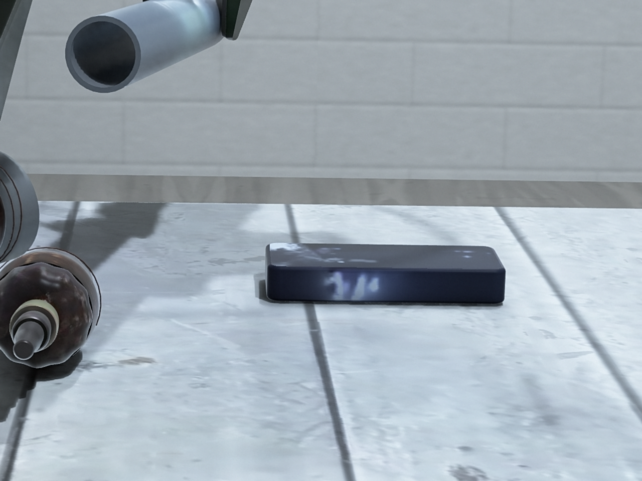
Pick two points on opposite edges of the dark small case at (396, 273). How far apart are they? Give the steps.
Physical size ≈ 8.7 cm
Endpoints: (264, 271), (505, 275)
Size in pixels = √((505 − 264)² + (275 − 271)²) = 241 px
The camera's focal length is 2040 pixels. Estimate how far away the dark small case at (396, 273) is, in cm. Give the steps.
Depth = focal length × physical size / size in pixels = 2040 × 8.7 / 241 = 73.6 cm
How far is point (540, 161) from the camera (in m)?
2.515
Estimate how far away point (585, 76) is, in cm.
249.5
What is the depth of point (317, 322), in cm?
71.1
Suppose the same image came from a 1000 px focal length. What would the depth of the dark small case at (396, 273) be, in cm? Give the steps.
Depth = focal length × physical size / size in pixels = 1000 × 8.7 / 241 = 36.1 cm
